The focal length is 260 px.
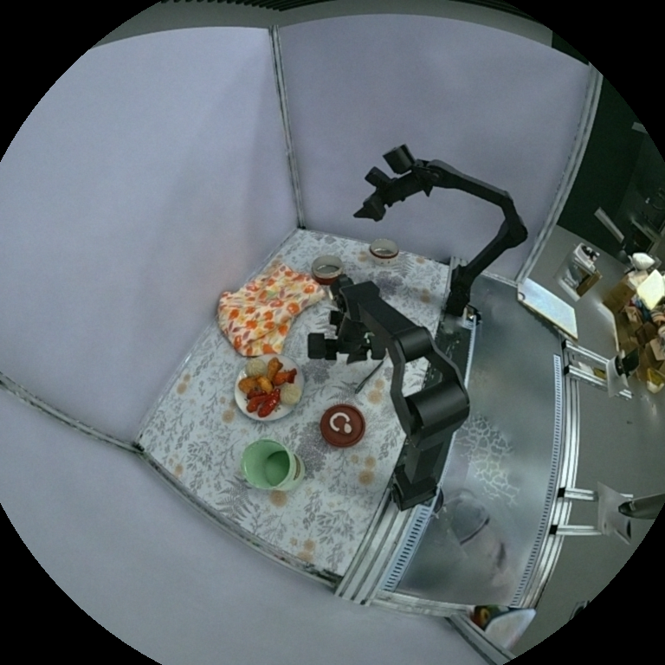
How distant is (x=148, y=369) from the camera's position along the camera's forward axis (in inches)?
25.54

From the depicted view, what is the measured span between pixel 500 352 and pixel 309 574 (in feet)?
2.813

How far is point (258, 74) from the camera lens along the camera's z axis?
54.2 centimetres

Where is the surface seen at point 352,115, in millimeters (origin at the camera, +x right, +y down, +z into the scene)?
(73, -777, 691)

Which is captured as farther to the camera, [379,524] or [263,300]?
[263,300]

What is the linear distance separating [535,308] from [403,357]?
2.888 ft

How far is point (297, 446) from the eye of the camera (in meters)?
0.607

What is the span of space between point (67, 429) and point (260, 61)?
1257 mm

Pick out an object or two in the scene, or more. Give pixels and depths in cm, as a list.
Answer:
- floral cloth [265,300]: 84.8 cm
- tall green food container [274,468]: 56.7 cm
- brown lid [341,420]: 62.4 cm
- pale rectangular panel [539,305]: 79.9 cm
- white lunch box [378,248]: 102.2 cm

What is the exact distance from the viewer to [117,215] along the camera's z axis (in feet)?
1.348

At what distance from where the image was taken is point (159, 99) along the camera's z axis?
1.114 ft

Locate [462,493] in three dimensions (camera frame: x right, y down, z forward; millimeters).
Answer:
(325, 400, 497)

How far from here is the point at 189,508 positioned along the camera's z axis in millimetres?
517

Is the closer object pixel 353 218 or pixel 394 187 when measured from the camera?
pixel 394 187

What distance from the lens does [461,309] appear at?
791mm

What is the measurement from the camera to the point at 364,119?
0.690 m

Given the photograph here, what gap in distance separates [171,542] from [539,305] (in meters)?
1.337

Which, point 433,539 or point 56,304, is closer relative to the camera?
point 56,304
